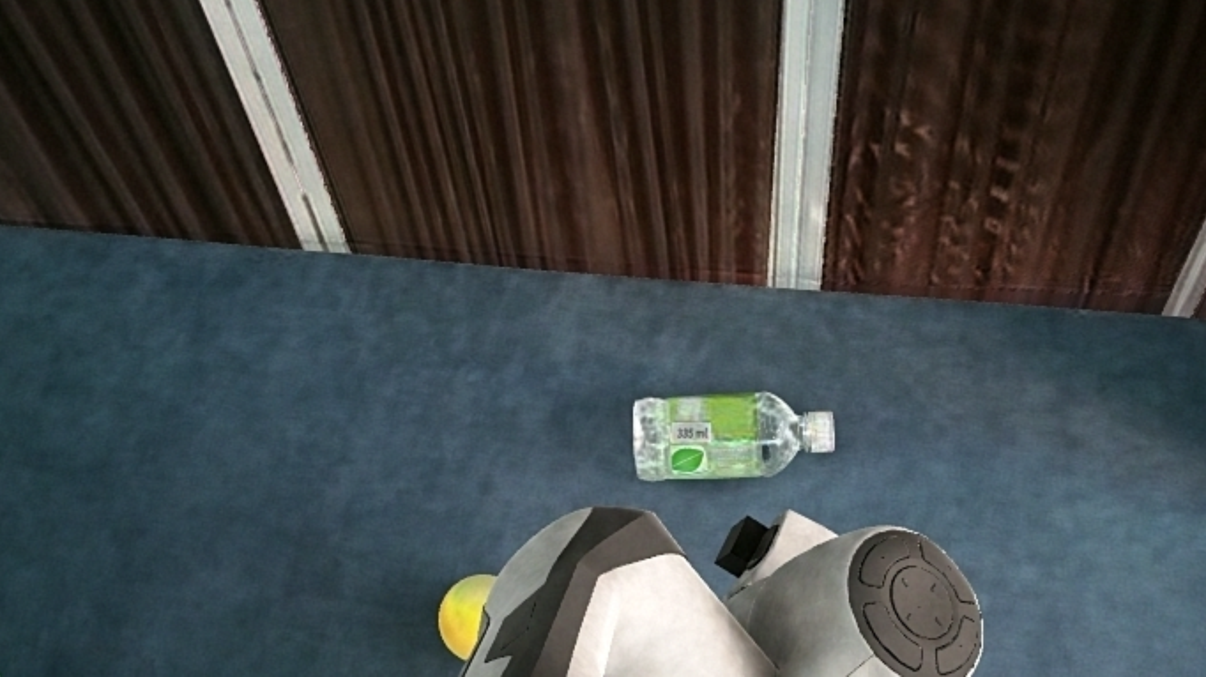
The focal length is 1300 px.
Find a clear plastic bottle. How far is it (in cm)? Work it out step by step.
Location: (692, 437)
Opposite edges: (633, 439), (811, 431)
Size in pixels = sqrt((811 - 633)**2 + (439 - 431)**2) = 178 px
Physical size ~ 14.3 cm
Depth = focal length * physical size / size in pixels = 1300 * 14.3 / 178 = 104.4 cm
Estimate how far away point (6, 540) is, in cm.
106.4
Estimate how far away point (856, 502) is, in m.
1.045
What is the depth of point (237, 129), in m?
1.286
